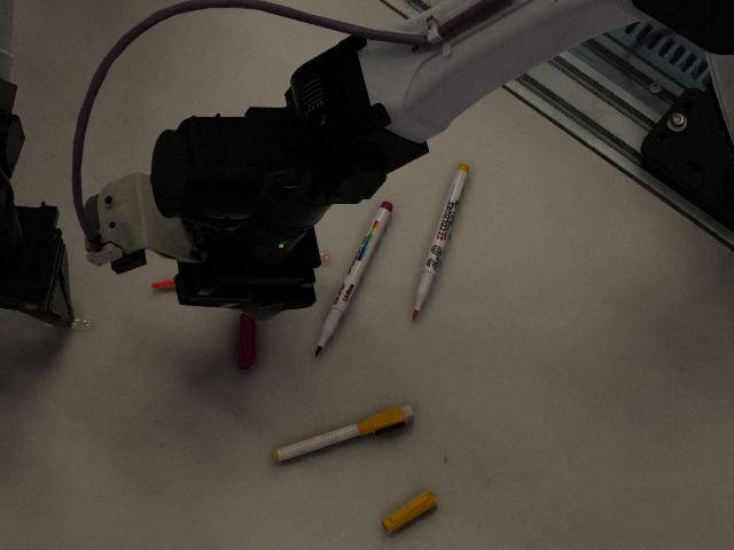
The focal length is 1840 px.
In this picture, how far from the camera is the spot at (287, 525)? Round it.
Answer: Roughly 1.3 m.
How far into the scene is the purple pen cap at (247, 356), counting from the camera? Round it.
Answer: Roughly 1.4 m.
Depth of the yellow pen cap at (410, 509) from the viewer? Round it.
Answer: Roughly 1.3 m.
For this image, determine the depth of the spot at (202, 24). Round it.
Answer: Roughly 1.5 m.
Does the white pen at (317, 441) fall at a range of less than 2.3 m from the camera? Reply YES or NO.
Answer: YES.
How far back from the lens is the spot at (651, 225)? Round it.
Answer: Roughly 1.4 m.
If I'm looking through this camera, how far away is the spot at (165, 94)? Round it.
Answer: Roughly 1.5 m.
